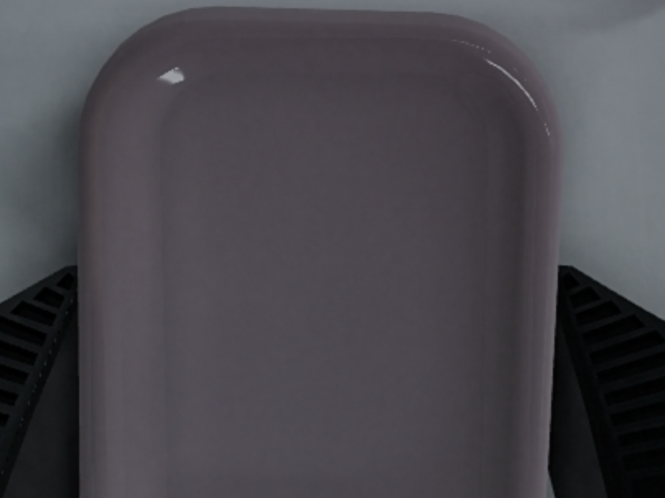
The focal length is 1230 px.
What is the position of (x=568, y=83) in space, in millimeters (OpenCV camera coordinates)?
(40, -28, 210)

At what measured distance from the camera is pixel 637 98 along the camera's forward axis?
0.210 m

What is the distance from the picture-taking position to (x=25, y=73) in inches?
8.37

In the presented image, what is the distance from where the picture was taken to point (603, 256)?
0.700 ft

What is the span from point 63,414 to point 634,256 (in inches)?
3.99

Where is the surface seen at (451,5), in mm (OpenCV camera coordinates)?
(21, -42, 213)

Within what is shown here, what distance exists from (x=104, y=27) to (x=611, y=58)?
0.285ft

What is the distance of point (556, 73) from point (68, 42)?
84 millimetres

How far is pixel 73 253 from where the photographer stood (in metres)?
0.217

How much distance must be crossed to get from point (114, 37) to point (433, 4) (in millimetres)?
55

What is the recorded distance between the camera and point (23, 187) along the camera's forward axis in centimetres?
21.5

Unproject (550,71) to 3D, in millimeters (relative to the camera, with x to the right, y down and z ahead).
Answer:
(37, -30, 210)

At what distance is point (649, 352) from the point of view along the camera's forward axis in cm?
16.8

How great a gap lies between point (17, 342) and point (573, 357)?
0.253ft

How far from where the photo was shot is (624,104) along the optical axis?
210mm

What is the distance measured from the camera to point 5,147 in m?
0.215

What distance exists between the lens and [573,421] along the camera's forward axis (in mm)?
166
